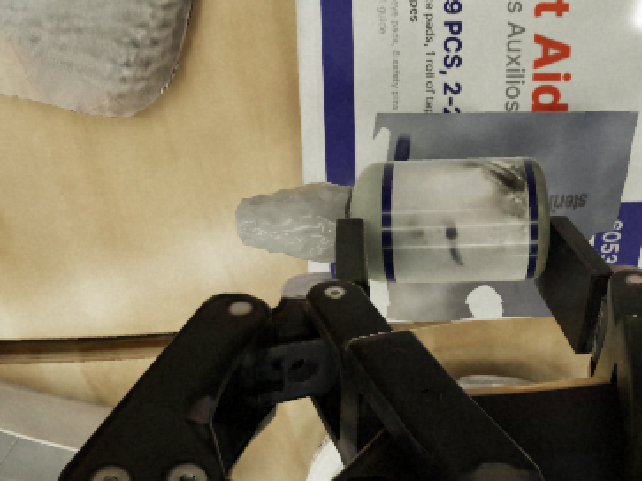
* **farther from viewpoint the spot at x=305, y=336 vs the spot at x=466, y=384:** the spot at x=466, y=384
* **depth reading for the spot at x=179, y=45:** 22.3 cm
* **the spot at x=195, y=179 camera distance:** 25.2 cm
* **the spot at x=531, y=439 depth from viewpoint:** 8.4 cm
* **the spot at x=308, y=106 depth value:** 20.6 cm
